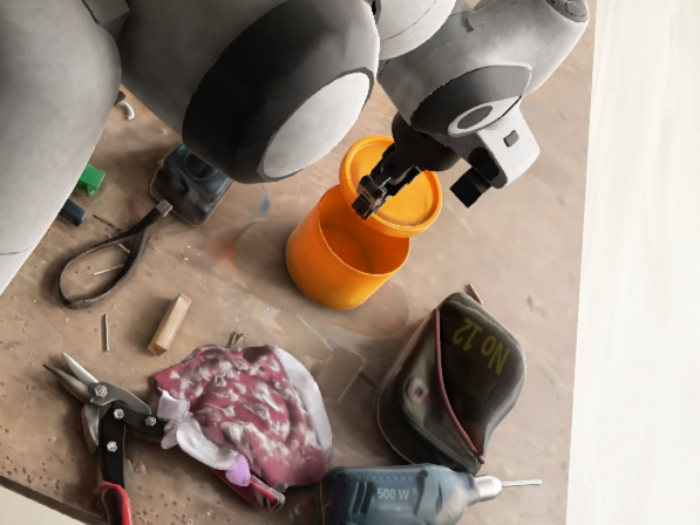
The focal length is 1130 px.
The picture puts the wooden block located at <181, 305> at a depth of 114.0 cm.
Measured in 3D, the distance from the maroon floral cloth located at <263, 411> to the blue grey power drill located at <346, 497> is 11.7 cm.
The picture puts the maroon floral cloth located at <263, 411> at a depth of 111.6 cm.
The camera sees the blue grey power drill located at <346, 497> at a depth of 108.7 cm.
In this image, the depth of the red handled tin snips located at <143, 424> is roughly 105.5 cm.
